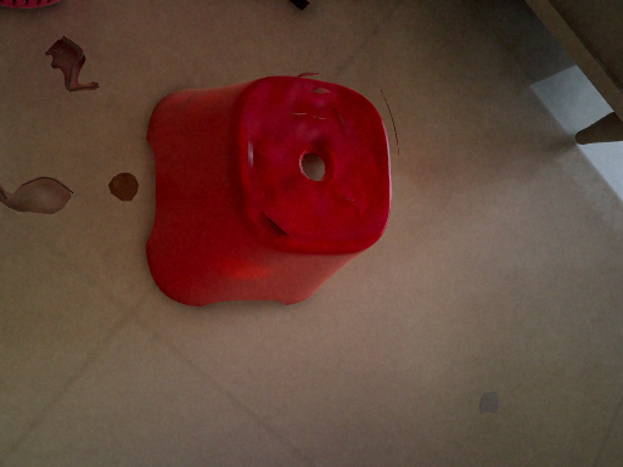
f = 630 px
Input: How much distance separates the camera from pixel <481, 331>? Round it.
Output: 1.03m
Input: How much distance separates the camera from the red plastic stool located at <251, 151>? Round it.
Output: 0.64m
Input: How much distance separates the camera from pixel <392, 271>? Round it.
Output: 0.97m
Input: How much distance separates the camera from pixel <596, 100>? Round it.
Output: 1.26m
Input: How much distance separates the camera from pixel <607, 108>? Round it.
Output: 1.27m
